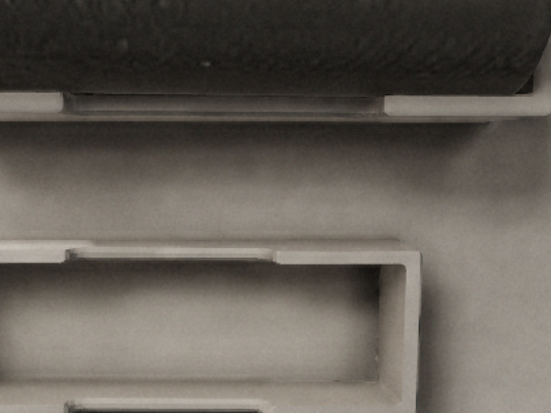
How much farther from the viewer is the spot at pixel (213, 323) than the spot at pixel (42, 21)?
By about 31 millimeters.

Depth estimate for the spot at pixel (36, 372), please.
118 millimeters from the camera.

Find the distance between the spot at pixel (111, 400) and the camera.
Depth: 109 millimeters.

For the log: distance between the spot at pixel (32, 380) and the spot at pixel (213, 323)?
Roughly 23 millimeters in a straight line.

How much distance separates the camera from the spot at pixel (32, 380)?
Roughly 118 millimeters.

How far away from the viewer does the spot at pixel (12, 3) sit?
88 millimeters or so.

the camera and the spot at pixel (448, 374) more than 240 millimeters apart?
no

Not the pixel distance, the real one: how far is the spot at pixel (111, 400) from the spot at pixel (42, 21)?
Approximately 43 millimeters.

